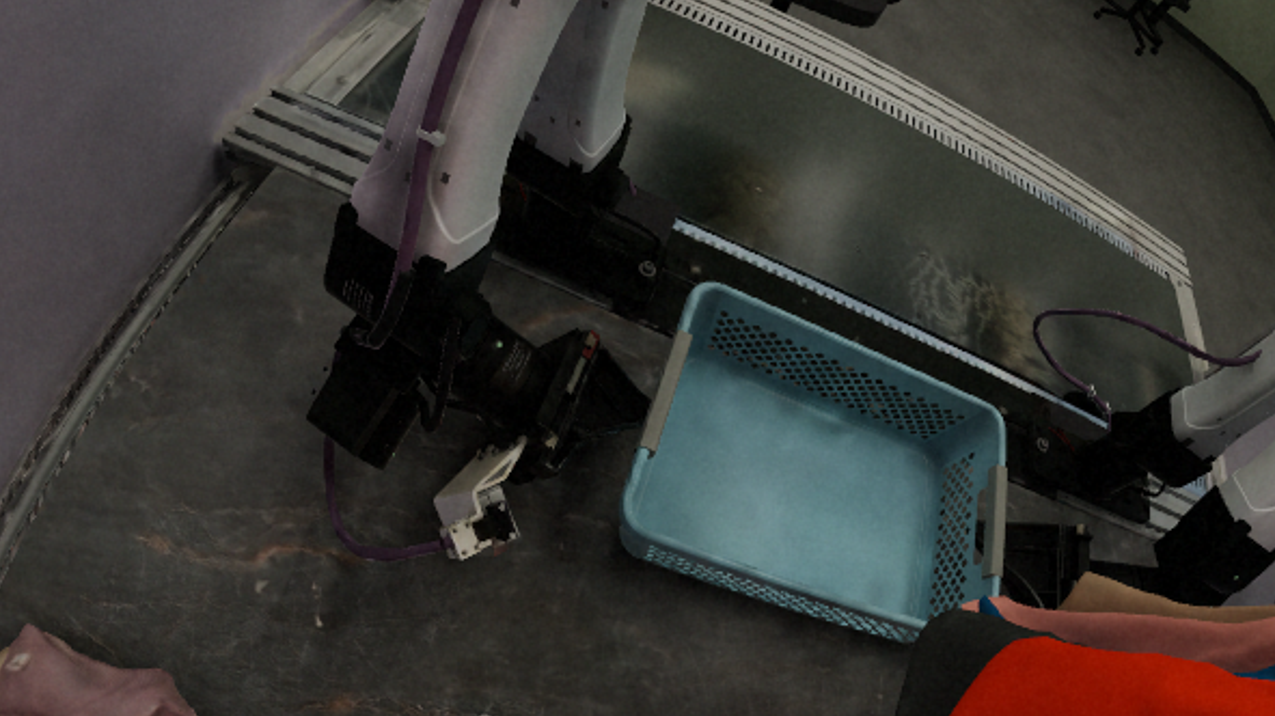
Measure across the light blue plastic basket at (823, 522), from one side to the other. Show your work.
True span ≈ 21.9 cm
Edge pixels: (787, 610), (873, 351)
Span in pixels = √((873 - 787)² + (610 - 351)²) = 273 px
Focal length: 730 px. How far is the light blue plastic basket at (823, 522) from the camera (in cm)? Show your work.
Depth = focal length · true span / span in pixels = 730 · 21.9 / 273 = 58.6 cm
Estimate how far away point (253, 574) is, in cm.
41.7
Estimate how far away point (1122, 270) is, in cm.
94.7
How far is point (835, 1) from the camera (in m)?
1.664
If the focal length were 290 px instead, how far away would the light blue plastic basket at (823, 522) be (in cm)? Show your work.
Depth = focal length · true span / span in pixels = 290 · 21.9 / 273 = 23.3 cm
